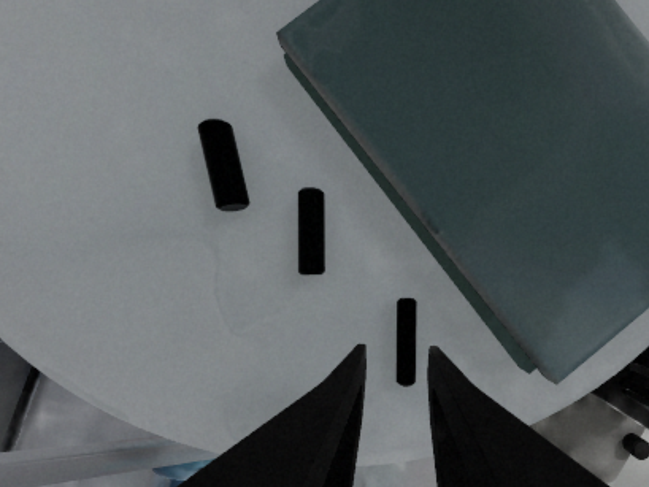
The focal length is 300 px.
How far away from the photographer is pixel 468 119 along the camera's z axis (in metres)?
0.13

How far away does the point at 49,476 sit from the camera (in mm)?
355

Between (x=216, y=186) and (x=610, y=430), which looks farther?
(x=610, y=430)

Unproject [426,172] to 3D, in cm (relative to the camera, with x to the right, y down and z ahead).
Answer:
(5.1, -3.3, 13.5)

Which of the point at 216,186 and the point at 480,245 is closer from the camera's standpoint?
the point at 480,245

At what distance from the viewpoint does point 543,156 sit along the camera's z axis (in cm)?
12.3

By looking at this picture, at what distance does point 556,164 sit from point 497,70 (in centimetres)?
5.3

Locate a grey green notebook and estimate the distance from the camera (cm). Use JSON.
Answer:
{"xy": [506, 46], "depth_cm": 13.2}

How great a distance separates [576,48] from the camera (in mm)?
125

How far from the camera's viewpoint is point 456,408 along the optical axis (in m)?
0.06

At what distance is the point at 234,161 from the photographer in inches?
6.45

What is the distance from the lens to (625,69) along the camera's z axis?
0.12 m

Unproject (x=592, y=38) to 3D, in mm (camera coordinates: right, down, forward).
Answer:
(133, -100, 124)

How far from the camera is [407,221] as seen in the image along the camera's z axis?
152 mm

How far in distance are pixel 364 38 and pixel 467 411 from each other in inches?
6.39

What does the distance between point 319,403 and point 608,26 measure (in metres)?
0.21

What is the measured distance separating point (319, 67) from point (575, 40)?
0.411 ft
